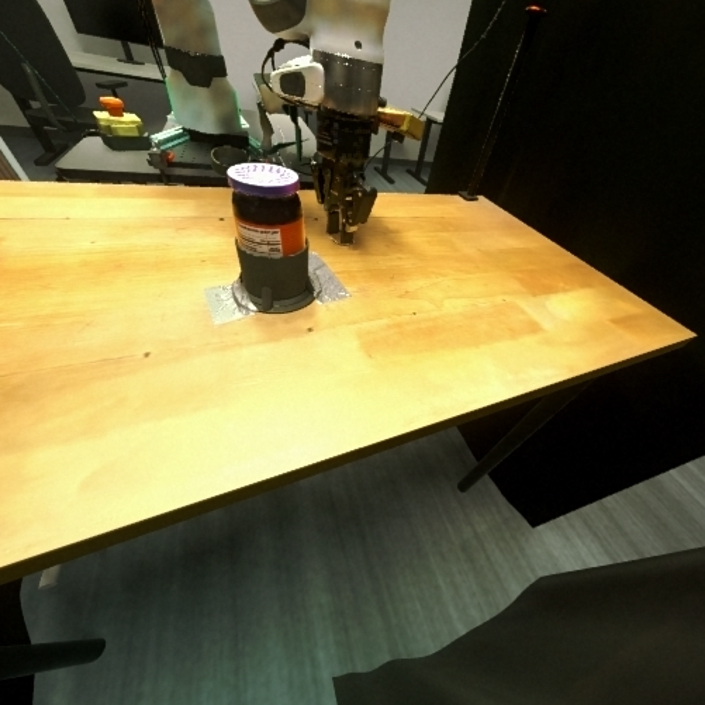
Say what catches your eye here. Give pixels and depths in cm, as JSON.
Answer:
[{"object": "curved white shell", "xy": [272, 102], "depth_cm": 61.5}, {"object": "dark jar", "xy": [261, 232], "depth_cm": 28.5}, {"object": "black taped holder", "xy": [282, 276], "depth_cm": 32.3}, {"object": "stop button", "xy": [114, 125], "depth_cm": 67.2}]

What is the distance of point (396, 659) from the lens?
0.769m

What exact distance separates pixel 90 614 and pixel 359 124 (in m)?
1.246

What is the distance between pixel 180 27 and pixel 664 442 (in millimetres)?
1332

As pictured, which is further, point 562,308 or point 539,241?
point 539,241

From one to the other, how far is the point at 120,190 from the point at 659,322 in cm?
94.7

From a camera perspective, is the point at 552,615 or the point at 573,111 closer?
the point at 573,111

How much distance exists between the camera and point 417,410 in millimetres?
267

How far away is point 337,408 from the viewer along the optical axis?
26.4cm

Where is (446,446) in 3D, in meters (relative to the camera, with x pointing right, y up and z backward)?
(0.423, -0.384, -1.147)

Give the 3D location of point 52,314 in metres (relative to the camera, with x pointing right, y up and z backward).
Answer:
(-0.292, 0.042, -0.322)

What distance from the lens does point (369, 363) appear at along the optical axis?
0.990 ft

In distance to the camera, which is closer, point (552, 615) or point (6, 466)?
point (6, 466)

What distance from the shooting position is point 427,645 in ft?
2.577

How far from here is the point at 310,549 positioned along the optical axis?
0.923 metres

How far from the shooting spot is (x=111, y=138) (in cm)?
68.4

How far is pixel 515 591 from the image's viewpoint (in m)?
0.851

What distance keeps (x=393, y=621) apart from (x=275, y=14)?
4.102 ft
